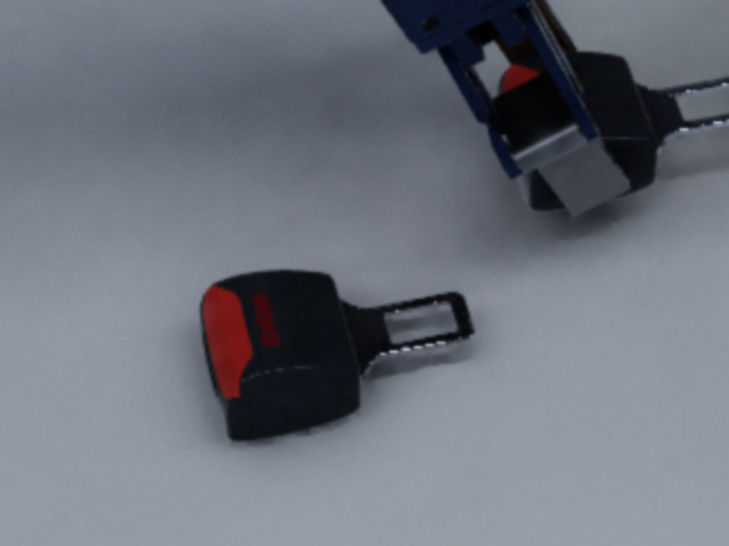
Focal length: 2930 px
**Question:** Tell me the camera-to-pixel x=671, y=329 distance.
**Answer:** It's 38.6 in away.

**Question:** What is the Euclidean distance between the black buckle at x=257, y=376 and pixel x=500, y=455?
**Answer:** 3.3 in

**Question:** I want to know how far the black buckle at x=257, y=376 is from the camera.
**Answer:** 36.8 in from the camera.

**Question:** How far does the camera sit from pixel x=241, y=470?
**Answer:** Close to 37.4 in.

